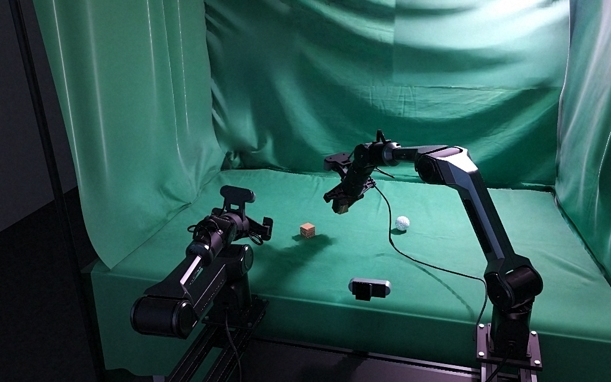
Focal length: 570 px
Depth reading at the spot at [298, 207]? 1.77 m
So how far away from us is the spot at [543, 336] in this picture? 1.18 m
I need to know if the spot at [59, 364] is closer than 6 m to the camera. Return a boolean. true
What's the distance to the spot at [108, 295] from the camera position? 1.49 m
